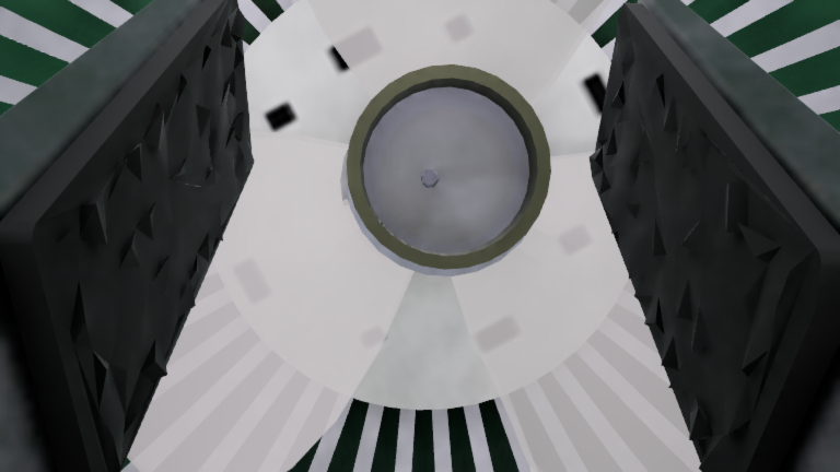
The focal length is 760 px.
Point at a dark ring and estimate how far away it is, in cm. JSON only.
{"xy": [462, 75], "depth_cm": 10.5}
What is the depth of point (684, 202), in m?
0.061
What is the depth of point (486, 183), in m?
0.113
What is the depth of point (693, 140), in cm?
5.8
